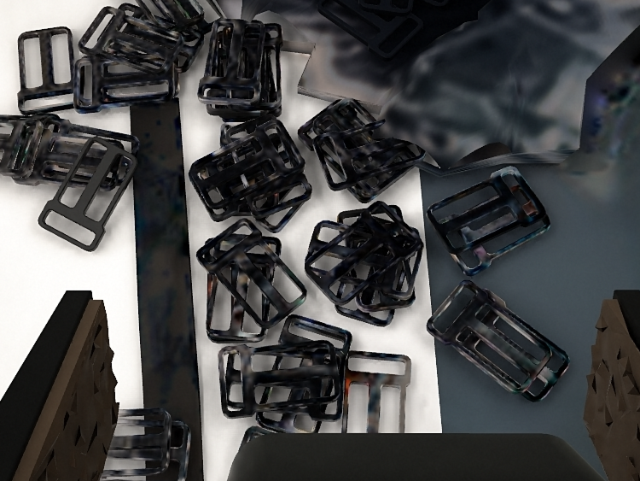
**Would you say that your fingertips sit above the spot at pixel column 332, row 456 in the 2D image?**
yes

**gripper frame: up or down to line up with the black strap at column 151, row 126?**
down

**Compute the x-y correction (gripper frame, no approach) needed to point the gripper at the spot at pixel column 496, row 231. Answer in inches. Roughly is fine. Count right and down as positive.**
2, 2

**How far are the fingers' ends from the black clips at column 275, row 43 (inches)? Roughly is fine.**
8

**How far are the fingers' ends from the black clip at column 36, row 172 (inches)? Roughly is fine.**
7

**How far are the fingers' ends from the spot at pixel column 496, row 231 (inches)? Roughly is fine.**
6

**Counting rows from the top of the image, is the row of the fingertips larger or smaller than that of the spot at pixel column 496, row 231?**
larger

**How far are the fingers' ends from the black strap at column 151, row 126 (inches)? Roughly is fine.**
7

